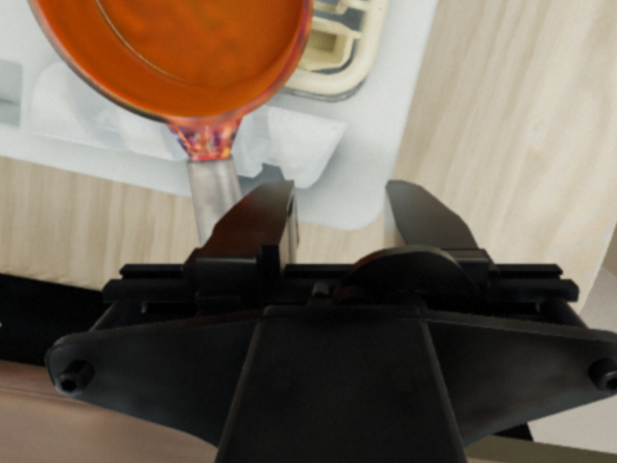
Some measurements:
Question: Is the yellow dish rack seen at (325, 51) nearer to the point the photo was taken from than the orange pot seen at (216, 10)?
Answer: No

Question: How far is the surface at (185, 270) from me, looking through this camera in cm? A rough figure will do.
Answer: 10 cm

Question: How much more distant from the viewpoint is the surface at (211, 185) than the surface at (276, 212) in cm? A rough figure will do.
Answer: 5 cm

Question: Taking depth into account, what's the distance between the yellow dish rack seen at (325, 51) and the orange pot seen at (216, 10) in cm? A rough figure will do.
Answer: 6 cm

Question: Is the surface at (130, 393) less than 20 cm out from the lens?
Answer: Yes

Question: How far does the camera sit from the surface at (181, 198) in cm? A rough figure will do.
Answer: 28 cm

